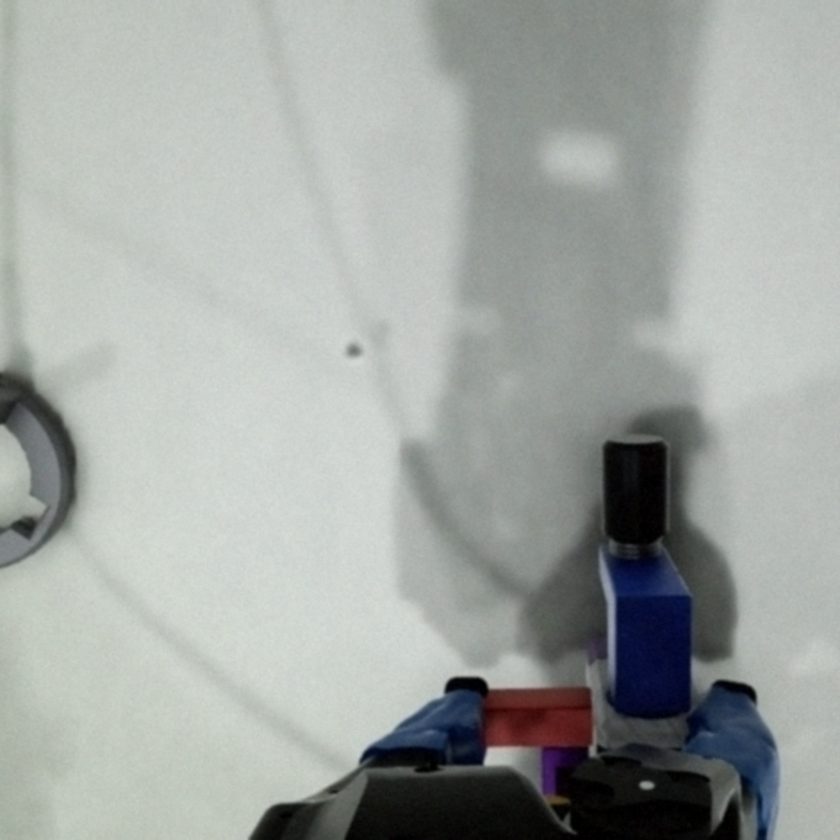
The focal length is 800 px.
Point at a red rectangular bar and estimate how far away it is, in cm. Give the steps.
Pixel: (554, 708)
Opposite edges: (484, 718), (591, 716)
Size in the image = sqrt((591 - 484)^2 + (718 - 716)^2) = 107 px
Real size ≈ 2.4 cm
Distance from the camera = focal length * real size / size in the image = 800 * 2.4 / 107 = 17.9 cm
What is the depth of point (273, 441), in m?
0.204
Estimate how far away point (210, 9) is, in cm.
18.8
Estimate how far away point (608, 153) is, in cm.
19.3
